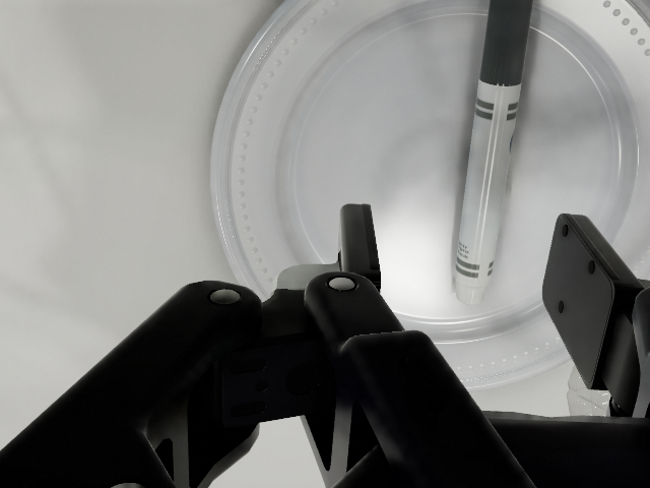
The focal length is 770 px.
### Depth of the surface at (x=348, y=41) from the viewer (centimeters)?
~27.7cm

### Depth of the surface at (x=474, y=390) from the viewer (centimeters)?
~33.2cm

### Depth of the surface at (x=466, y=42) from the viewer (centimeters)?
~28.1cm

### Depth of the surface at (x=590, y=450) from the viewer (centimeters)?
~9.3cm

